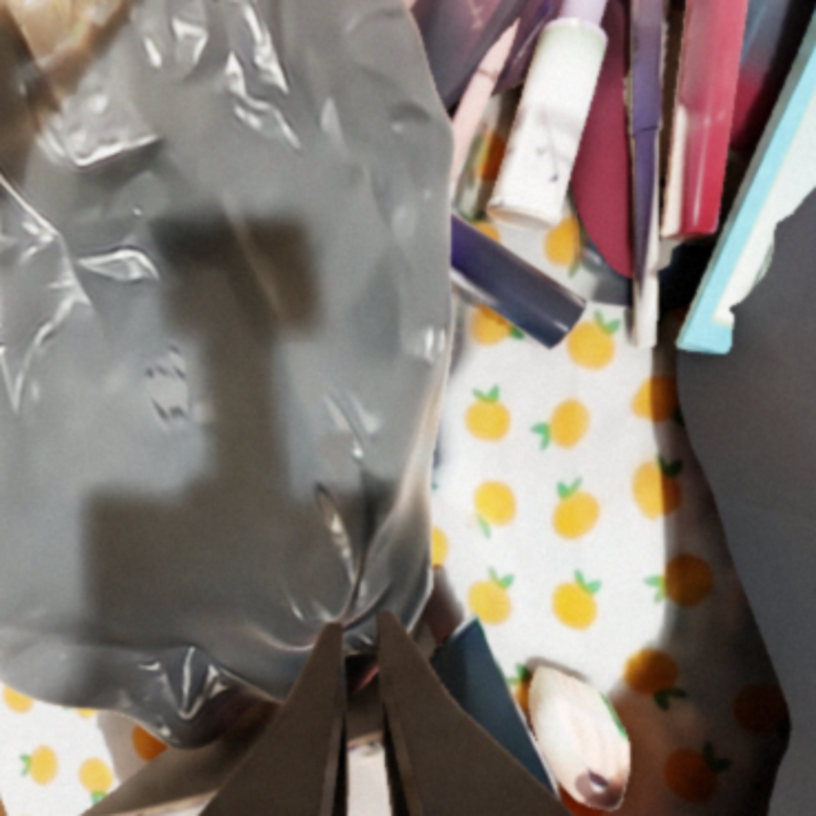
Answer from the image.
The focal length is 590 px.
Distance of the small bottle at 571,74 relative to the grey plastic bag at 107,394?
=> 18.8cm
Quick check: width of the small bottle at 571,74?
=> 2.3cm
